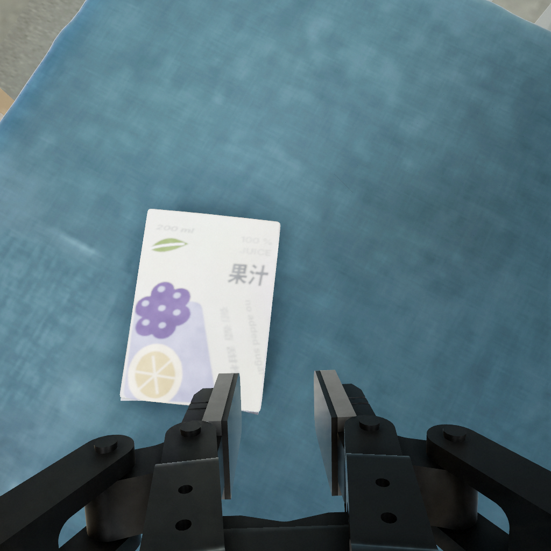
Checking pixel column 224, row 481 against pixel column 207, row 286, the farther from the camera turns out to be pixel column 207, row 286.
As the crow flies, pixel column 99, row 549 to pixel column 207, row 286 is 4.7 inches.
The image puts pixel column 516, row 472 at a depth of 3.5 inches.
From the lens, pixel column 347, row 450 is about 3.9 inches away.
Going straight from pixel column 516, row 472 to pixel column 458, row 495 covers 0.6 inches.
Comparing how far pixel column 458, row 495 and pixel column 240, row 415 are from the camera, the nearer is pixel column 458, row 495.
